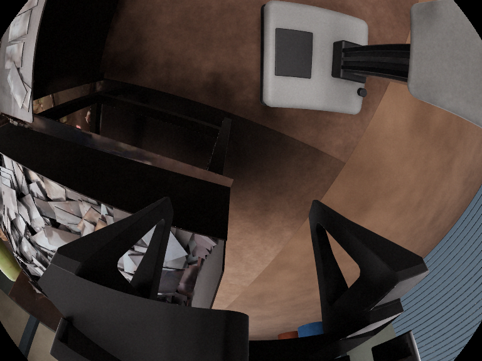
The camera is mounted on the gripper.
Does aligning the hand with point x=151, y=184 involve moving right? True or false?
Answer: False
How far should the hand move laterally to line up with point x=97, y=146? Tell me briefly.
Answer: Estimate: 31.3 cm to the left.
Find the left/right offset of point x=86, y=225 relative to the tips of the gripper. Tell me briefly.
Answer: 32.5 cm to the left to line up with point x=86, y=225.
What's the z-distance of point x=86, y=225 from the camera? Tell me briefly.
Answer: Depth: 30.5 cm.
